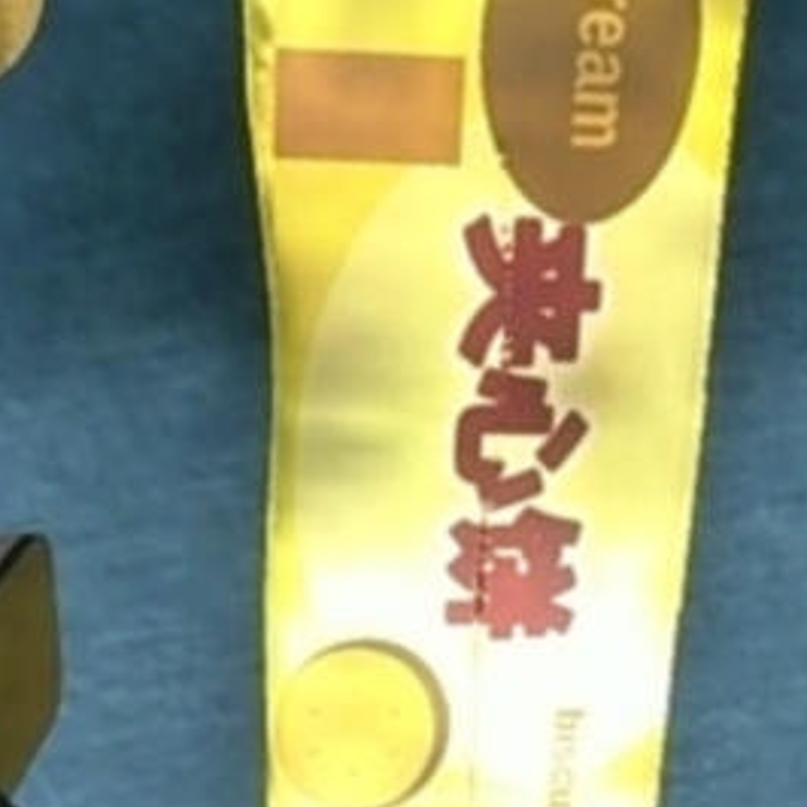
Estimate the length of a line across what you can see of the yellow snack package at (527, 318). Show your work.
Actual size ≈ 5.2 cm
Edges: (273, 327), (715, 313)
Size in pixels = √((715 − 273)² + (327 − 313)²) = 442 px
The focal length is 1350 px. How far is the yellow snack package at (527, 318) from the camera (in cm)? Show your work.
Distance from the camera = focal length × actual size ÷ size in pixels = 1350 × 5.2 ÷ 442 = 15.9 cm
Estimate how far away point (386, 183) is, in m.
0.153
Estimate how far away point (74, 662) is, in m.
0.222
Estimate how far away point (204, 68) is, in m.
0.193
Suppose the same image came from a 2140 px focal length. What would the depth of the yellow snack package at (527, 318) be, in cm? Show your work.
Distance from the camera = focal length × actual size ÷ size in pixels = 2140 × 5.2 ÷ 442 = 25.2 cm
